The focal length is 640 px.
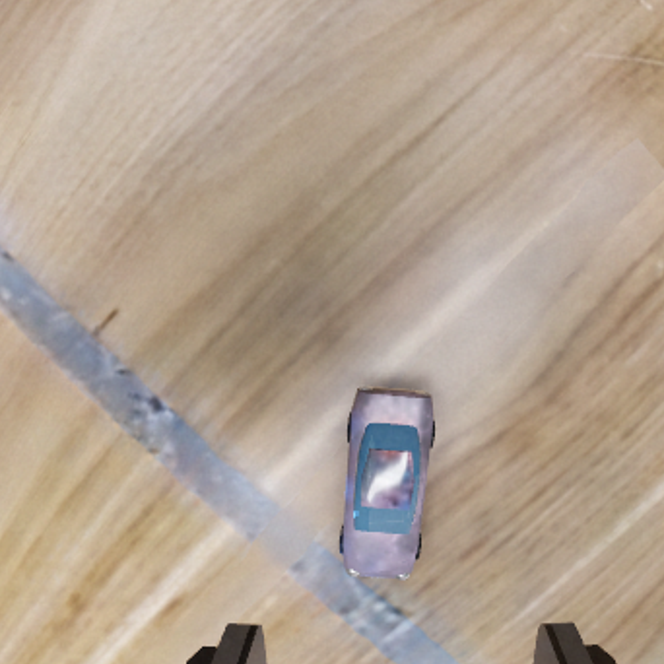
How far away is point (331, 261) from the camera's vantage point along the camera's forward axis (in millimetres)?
217

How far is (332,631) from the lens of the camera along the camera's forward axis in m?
0.237

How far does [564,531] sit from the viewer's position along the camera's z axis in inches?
8.82

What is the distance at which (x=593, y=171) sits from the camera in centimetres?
20.6

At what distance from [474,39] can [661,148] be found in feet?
0.243

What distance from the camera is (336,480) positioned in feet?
0.747

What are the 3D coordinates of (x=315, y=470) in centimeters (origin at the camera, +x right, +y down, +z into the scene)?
(-0.6, 5.0, 22.8)

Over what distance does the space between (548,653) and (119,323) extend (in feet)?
0.589

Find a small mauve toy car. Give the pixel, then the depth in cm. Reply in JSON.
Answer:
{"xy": [395, 529], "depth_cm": 21.3}

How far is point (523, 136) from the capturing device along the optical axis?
206 millimetres

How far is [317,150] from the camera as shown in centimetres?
21.2

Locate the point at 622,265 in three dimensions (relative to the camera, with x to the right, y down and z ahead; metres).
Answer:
(0.099, -0.027, 0.209)

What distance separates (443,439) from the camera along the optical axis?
22.3 cm

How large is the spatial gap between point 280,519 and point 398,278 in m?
0.098

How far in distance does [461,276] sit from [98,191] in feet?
0.428
